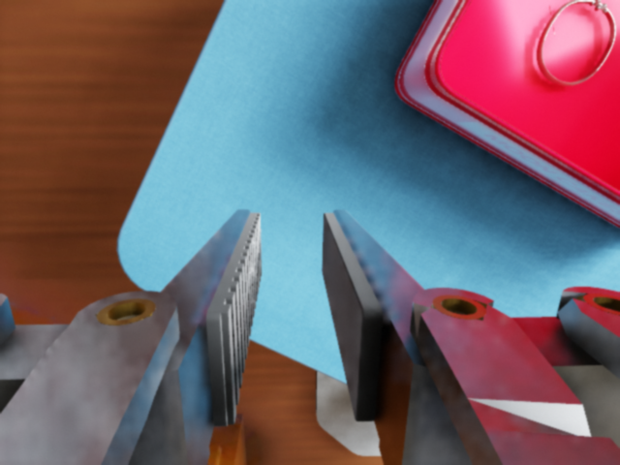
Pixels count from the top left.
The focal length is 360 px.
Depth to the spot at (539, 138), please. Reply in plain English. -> The distance from the camera to the spot at (539, 138) is 24.7 cm.
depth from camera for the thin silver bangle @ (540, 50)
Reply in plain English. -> The thin silver bangle @ (540, 50) sits 22.6 cm from the camera.
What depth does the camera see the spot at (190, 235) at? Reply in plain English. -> The estimated depth of the spot at (190, 235) from the camera is 25.6 cm.
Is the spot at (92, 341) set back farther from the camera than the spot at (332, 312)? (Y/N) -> N
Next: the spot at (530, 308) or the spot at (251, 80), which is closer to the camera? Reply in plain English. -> In this photo, of the spot at (530, 308) and the spot at (251, 80), the one closer to the camera is the spot at (251, 80).
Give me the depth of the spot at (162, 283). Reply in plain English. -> The z-distance from the camera to the spot at (162, 283) is 26.5 cm.
